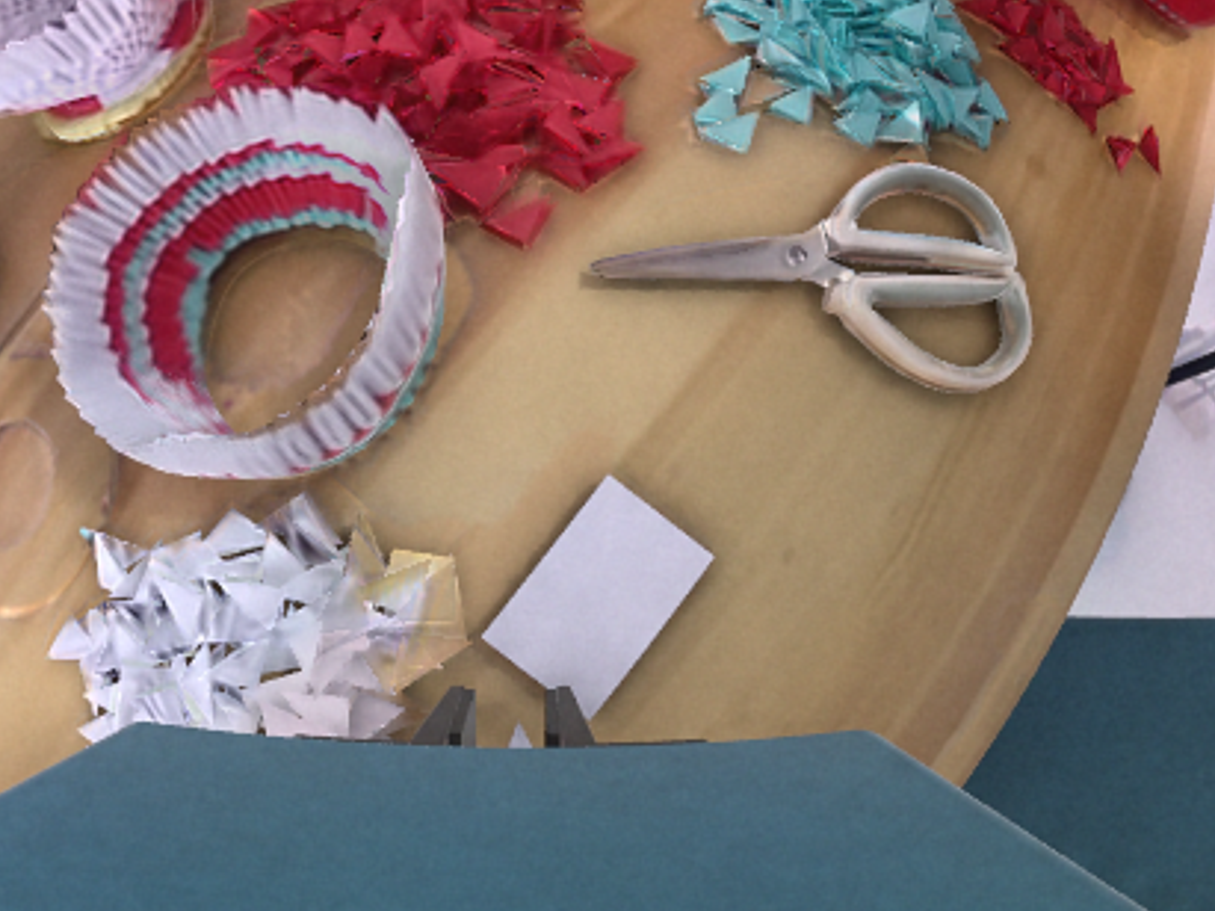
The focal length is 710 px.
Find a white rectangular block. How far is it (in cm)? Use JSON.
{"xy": [613, 590], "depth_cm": 21.2}
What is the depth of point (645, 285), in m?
0.236
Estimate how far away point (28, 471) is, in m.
0.227
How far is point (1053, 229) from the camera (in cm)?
24.2
